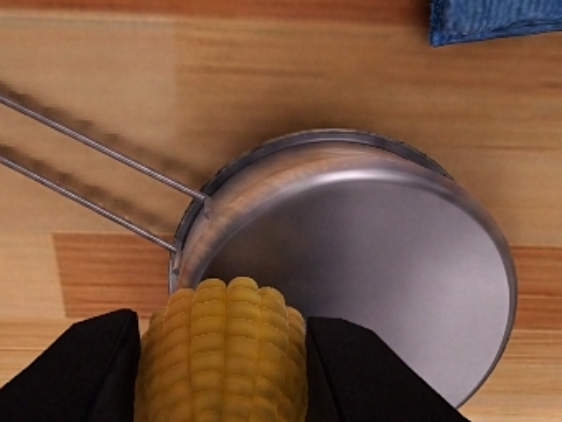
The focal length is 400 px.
<question>need distance the yellow corn at (x=236, y=417) to the silver metal pan at (x=341, y=193)
A) 3.0 cm
B) 10.2 cm
C) 1.6 cm
D) 5.5 cm</question>
<answer>D</answer>
<question>the camera and the silver metal pan at (x=341, y=193) more than 15 cm apart?
A) Yes
B) No</question>
<answer>B</answer>
<question>I want to know how far the yellow corn at (x=236, y=417) is from the camera.
A) 5.3 cm
B) 2.9 cm
C) 9.8 cm</question>
<answer>A</answer>
<question>So how far away from us is the surface at (x=519, y=259) in this picture?
A) 23.2 cm
B) 38.8 cm
C) 13.8 cm</question>
<answer>C</answer>
<question>Depth reading at the surface at (x=463, y=150)?
A) 19.8 cm
B) 12.5 cm</question>
<answer>B</answer>
<question>Does the camera see the surface at (x=346, y=386) from a shorter distance than the surface at (x=48, y=73)?
A) No
B) Yes</question>
<answer>B</answer>
<question>Is the surface at (x=83, y=107) more in the foreground than the surface at (x=282, y=389)?
A) No
B) Yes</question>
<answer>A</answer>
